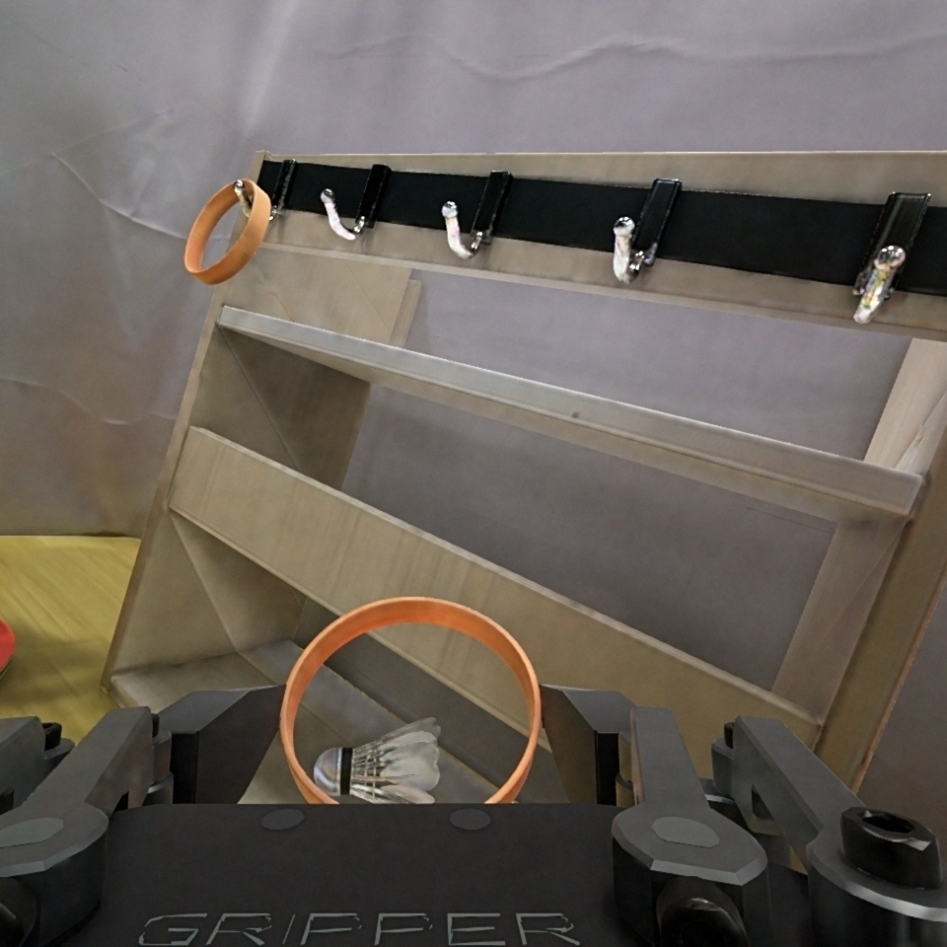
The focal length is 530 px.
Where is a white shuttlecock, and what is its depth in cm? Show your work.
Location: (409, 753)
Endpoints: (317, 760), (437, 760)
Size in pixels = 437 - 317 = 120 px
Actual size ≈ 7.9 cm
Depth = focal length × actual size / size in pixels = 530 × 7.9 / 120 = 34.9 cm
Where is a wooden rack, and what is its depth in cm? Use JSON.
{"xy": [274, 511], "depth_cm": 31.9}
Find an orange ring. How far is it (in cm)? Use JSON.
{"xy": [400, 607], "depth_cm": 16.8}
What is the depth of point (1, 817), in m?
0.04
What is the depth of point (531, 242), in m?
0.25
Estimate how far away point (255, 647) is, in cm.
49.3
